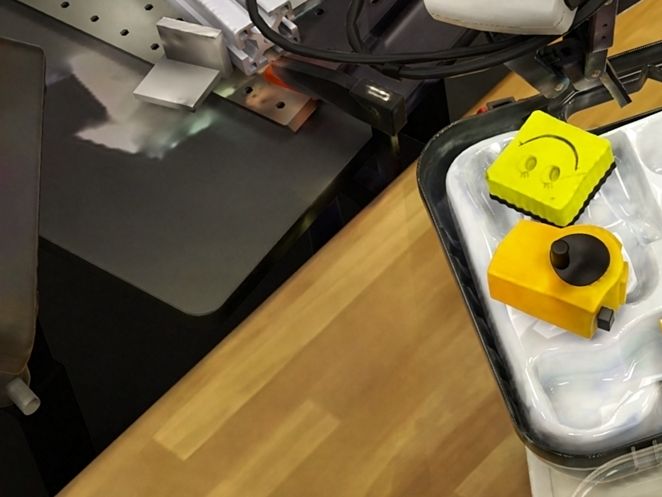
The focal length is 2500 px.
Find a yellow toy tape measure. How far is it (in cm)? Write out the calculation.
Position in the image: (520, 273)
Endpoints: (499, 244), (626, 296)
Apparent size = √((626 − 499)² + (296 − 244)²) = 137 px
Physical size ≈ 6.8 cm
Distance = focal length × physical size ÷ apparent size = 2500 × 6.8 ÷ 137 = 124.1 cm
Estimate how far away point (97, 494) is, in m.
1.42
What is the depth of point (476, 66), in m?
1.05
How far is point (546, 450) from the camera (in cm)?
122.1
